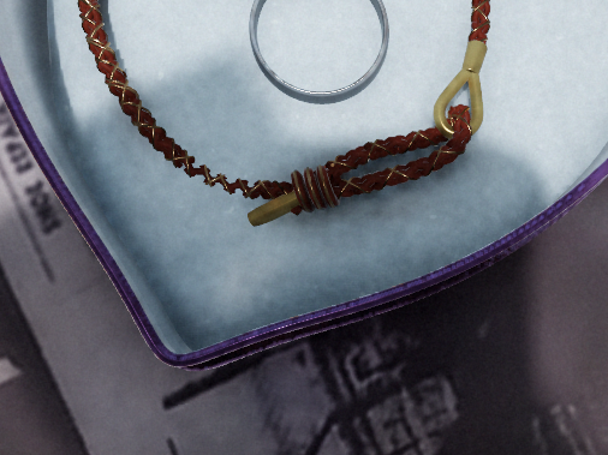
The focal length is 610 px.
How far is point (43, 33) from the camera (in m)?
0.10
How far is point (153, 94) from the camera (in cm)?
9.4
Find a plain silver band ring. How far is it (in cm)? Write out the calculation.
Location: (314, 97)
Opposite edges: (252, 51), (386, 15)
Size in the image = √((386 - 252)² + (51 - 15)²) = 139 px
Real size ≈ 2.1 cm
Distance from the camera = focal length × real size / size in the image = 610 × 2.1 / 139 = 9.2 cm
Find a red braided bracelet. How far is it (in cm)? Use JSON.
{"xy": [302, 195], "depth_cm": 9.1}
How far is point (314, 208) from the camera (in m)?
0.10
